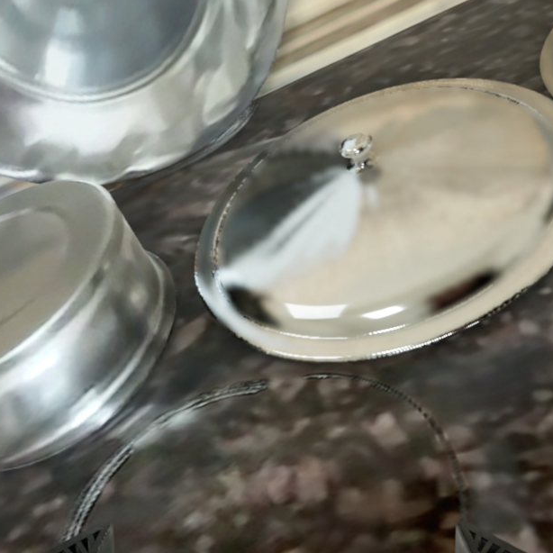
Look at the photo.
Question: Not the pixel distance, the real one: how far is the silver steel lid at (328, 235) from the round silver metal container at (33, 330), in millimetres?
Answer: 145 millimeters

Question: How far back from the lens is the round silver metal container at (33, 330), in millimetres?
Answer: 328 millimeters

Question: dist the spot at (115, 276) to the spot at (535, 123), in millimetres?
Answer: 228 millimeters

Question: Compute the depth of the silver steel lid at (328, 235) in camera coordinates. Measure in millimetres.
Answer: 358 millimeters

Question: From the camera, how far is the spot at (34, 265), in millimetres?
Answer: 367 millimeters

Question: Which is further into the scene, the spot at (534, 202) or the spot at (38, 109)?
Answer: The spot at (38, 109)

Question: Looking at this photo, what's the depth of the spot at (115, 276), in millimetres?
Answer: 357 millimeters

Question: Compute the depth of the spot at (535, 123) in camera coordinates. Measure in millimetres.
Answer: 371 millimeters

